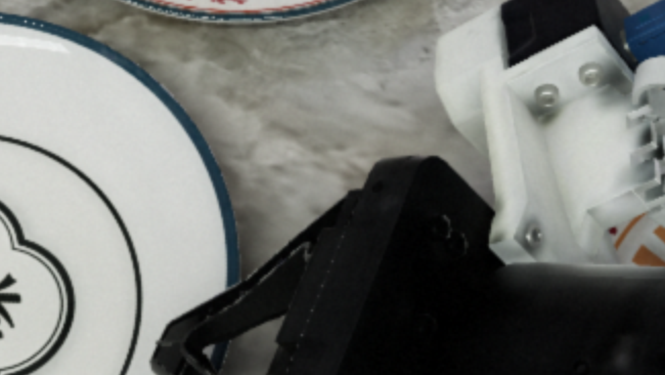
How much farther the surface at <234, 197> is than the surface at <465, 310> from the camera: fourteen centimetres.
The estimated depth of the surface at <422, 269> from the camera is twenty-four centimetres.
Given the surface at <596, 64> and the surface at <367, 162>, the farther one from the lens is the surface at <367, 162>.
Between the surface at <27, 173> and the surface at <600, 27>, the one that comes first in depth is the surface at <600, 27>.
